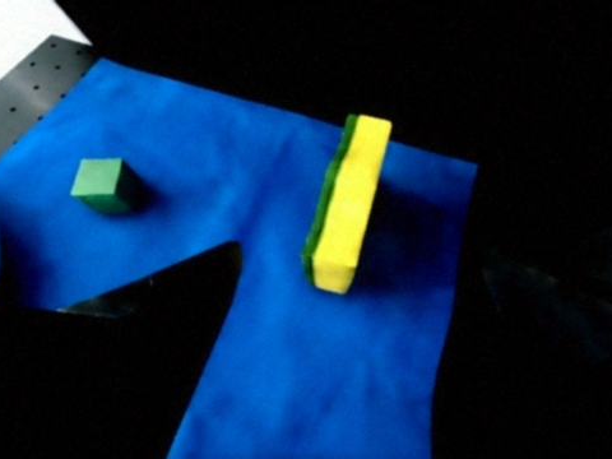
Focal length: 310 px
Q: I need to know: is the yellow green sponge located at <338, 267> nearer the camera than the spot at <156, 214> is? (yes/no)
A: Yes.
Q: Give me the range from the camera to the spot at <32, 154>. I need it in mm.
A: 282 millimeters.
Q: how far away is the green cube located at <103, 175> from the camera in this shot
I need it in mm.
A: 234 millimeters.
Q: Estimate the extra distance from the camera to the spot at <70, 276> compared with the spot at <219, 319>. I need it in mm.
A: 141 millimeters.
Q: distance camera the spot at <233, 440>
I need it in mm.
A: 188 millimeters.
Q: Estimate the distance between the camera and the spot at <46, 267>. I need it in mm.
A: 240 millimeters.
